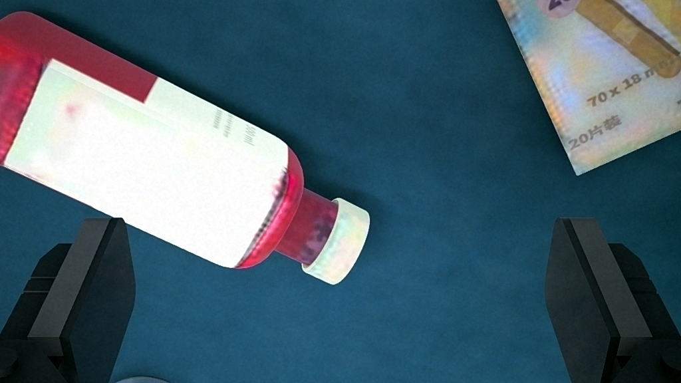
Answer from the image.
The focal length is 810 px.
### Depth estimate for the bottle @ (198, 169), please. In cm, please. Round it. Say it as you would aloud.
thirty-five centimetres

### Give the depth of the spot at pixel (118, 161) relative to the camera. In cm, please. Round it. Say it as you would aloud.
thirty-four centimetres

### From where this photo was taken, how far away is the spot at pixel (316, 347)? In cm, please. Round it. Say it as you would aloud.
forty-six centimetres

### The spot at pixel (77, 251) closer than the spot at pixel (671, 53)?
yes

### Need depth of the spot at pixel (182, 310) from the camera. In cm, please. Round it. Say it as you would aloud.
forty-five centimetres

### From where this photo was taken, how far away is the spot at pixel (451, 344)? In cm, please. Round it. Say it as you would aloud.
forty-six centimetres

### how far away is the spot at pixel (451, 344) from the spot at pixel (175, 276)
In cm, please. Round it. Say it as you would aloud.
sixteen centimetres

### How far would I have to move to get from the spot at pixel (118, 161) to the bottle @ (198, 169) in a straight line? In cm, please. Round it. Say it as you would aloud.
three centimetres

